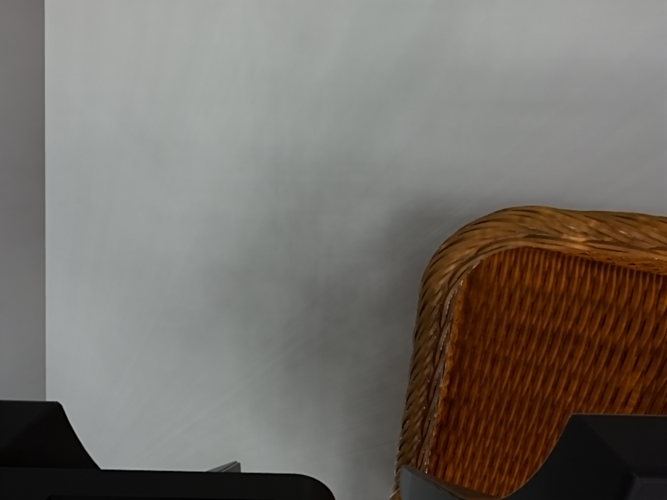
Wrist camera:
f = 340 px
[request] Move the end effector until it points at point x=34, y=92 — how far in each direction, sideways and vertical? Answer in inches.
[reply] Left by 10.2 in, then up by 6.8 in
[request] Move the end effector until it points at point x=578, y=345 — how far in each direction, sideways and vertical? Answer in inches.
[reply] Right by 5.6 in, then up by 0.9 in
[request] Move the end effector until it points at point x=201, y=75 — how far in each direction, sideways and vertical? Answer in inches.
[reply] Left by 3.4 in, then up by 6.9 in
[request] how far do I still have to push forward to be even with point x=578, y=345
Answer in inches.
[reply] 2.3 in
